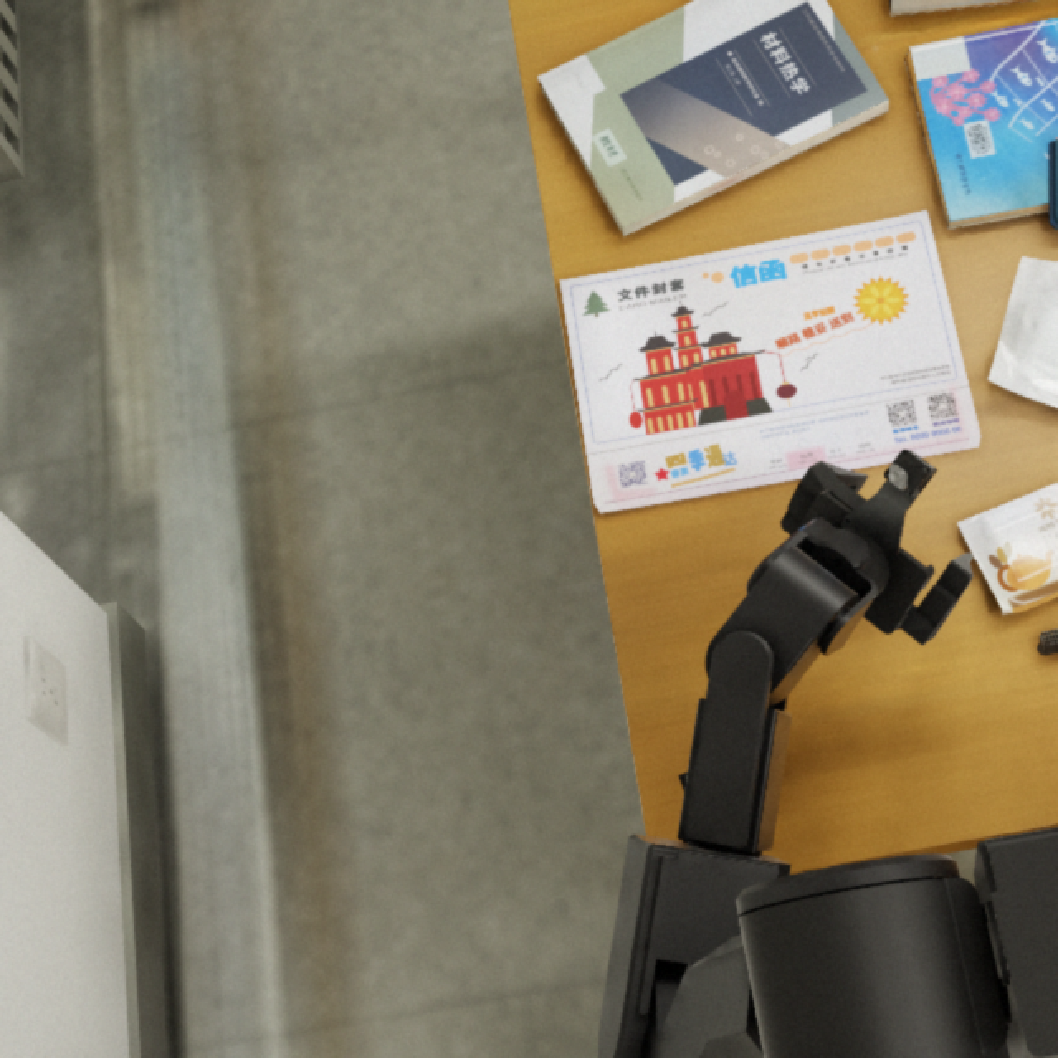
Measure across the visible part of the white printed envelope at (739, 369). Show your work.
True span ≈ 32.4 cm
Endpoints: (578, 400), (955, 328)
Span in the image = √((955 − 578)² + (400 − 328)²) = 384 px
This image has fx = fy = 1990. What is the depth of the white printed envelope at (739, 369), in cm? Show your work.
Depth = focal length × true span ÷ span in the image = 1990 × 32.4 ÷ 384 = 167.9 cm
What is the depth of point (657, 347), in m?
1.72
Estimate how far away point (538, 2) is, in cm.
189.2
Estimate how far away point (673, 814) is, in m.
1.55
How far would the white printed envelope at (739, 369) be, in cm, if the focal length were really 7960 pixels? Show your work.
Depth = focal length × true span ÷ span in the image = 7960 × 32.4 ÷ 384 = 671.6 cm
